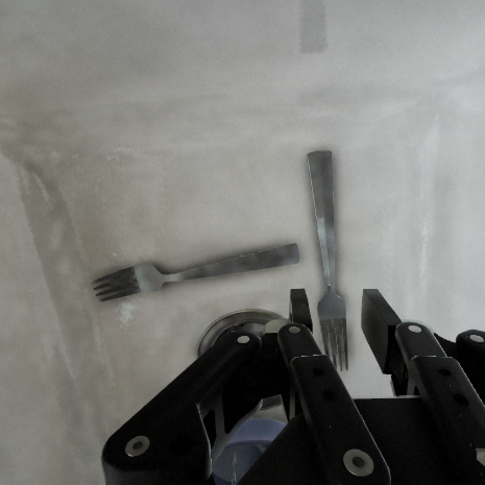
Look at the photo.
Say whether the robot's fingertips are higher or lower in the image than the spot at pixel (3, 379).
The robot's fingertips are higher in the image.
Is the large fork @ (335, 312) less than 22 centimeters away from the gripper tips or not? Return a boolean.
true
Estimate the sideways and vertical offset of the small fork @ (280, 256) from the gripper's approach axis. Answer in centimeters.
The sideways and vertical offset from the gripper's axis to the small fork @ (280, 256) is 2.2 centimeters to the left and 1.6 centimeters down.
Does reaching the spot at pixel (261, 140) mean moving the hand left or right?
Left, as far as I can tell.
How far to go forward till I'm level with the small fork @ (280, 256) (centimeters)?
About 13.6 centimeters, forward only.
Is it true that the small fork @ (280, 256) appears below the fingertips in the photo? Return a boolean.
False.
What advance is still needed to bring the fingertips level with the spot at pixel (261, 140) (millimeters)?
Approximately 133 millimeters.
